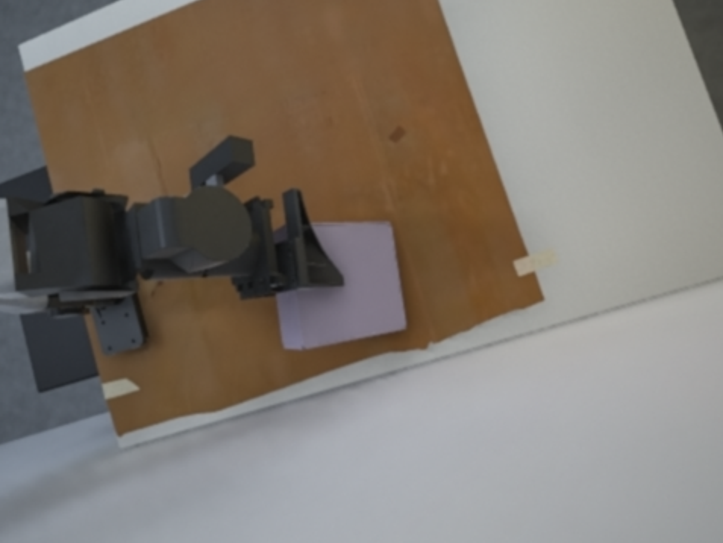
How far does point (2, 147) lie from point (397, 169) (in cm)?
169.0

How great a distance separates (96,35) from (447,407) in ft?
2.478

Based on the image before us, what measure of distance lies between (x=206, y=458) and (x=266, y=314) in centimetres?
21.7

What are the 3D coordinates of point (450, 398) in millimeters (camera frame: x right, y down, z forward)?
(79, 118, 362)

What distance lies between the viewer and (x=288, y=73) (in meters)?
0.573

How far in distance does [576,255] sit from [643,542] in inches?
18.07

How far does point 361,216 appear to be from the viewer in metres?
0.556

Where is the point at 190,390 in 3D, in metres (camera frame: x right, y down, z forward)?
(-0.261, 0.181, 0.542)

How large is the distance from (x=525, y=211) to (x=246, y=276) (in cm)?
38.6

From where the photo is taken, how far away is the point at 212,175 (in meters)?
0.369

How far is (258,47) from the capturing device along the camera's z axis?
577mm

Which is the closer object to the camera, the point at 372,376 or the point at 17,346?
the point at 372,376

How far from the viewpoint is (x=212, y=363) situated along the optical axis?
1.787 feet

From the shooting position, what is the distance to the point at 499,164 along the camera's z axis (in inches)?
22.08

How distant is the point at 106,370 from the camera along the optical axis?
1.794ft

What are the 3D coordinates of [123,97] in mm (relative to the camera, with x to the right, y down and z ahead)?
(-381, -275, 577)

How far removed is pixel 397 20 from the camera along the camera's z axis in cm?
57.4

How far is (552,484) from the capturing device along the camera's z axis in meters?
0.191

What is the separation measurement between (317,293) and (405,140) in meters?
0.270

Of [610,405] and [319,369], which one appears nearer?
[610,405]

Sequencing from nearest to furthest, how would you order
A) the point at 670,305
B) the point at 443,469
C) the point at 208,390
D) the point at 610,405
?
the point at 443,469 < the point at 610,405 < the point at 670,305 < the point at 208,390

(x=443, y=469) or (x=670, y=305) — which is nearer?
(x=443, y=469)

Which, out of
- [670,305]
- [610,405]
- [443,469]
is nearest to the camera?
[443,469]
